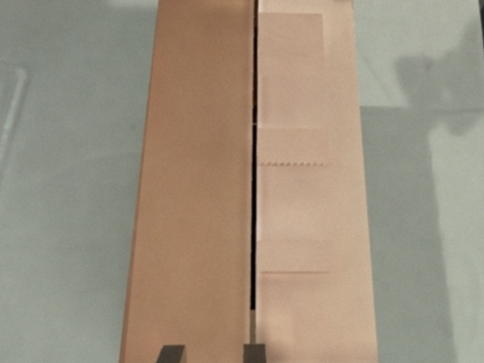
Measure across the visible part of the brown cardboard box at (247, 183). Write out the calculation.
Actual size ≈ 10.5 cm
Edge pixels: (138, 183), (365, 183)
Size in the image = 365 − 138 = 227 px
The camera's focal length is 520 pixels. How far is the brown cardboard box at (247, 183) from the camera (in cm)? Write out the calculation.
Distance from the camera = focal length × actual size ÷ size in the image = 520 × 10.5 ÷ 227 = 24.1 cm
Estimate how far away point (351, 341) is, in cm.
21.6
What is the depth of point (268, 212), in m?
0.235
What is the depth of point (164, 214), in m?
0.233
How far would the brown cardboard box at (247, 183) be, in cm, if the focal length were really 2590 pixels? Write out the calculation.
Distance from the camera = focal length × actual size ÷ size in the image = 2590 × 10.5 ÷ 227 = 119.8 cm
